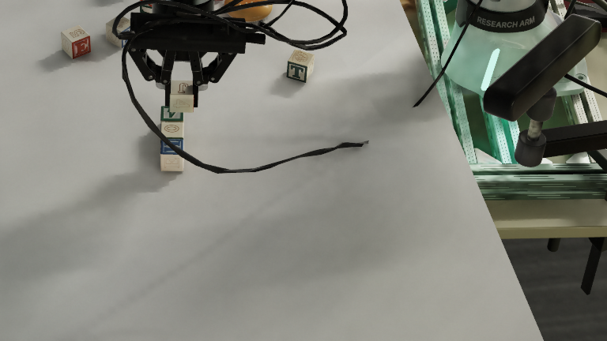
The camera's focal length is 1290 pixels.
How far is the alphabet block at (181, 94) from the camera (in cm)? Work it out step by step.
Real size ≈ 4.0 cm
Edge pixels: (181, 111), (182, 80)
Apparent size = √((182 − 181)² + (111 − 80)²) = 31 px
Depth = focal length × real size / apparent size = 1290 × 4.0 / 31 = 166.5 cm
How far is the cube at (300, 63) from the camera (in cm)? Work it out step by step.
Real size ≈ 4.1 cm
Edge pixels: (296, 80), (304, 52)
Apparent size = √((304 − 296)² + (80 − 52)²) = 29 px
Depth = focal length × real size / apparent size = 1290 × 4.1 / 29 = 182.4 cm
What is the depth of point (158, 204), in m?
1.627
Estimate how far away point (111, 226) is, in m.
1.592
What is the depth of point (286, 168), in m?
1.690
